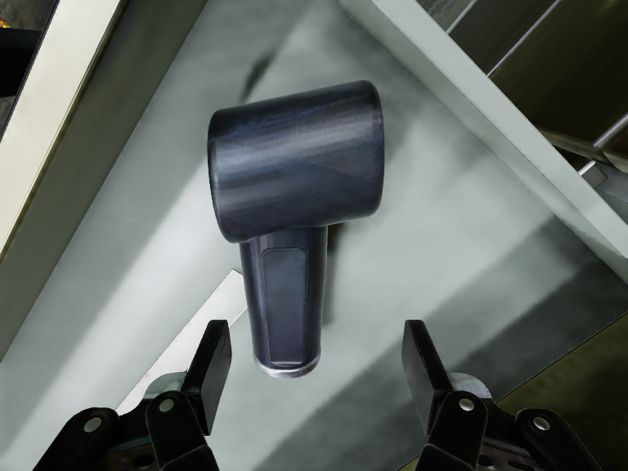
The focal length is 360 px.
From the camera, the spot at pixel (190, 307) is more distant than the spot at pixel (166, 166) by 5 cm.
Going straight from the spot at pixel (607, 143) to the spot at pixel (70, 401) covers 43 cm.
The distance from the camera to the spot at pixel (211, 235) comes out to 23 cm.
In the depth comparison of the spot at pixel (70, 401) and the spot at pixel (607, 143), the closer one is the spot at pixel (607, 143).
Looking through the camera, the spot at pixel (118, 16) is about 11 cm away.
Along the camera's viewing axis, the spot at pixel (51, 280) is 24 cm out.
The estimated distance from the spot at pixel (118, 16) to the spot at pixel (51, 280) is 20 cm.
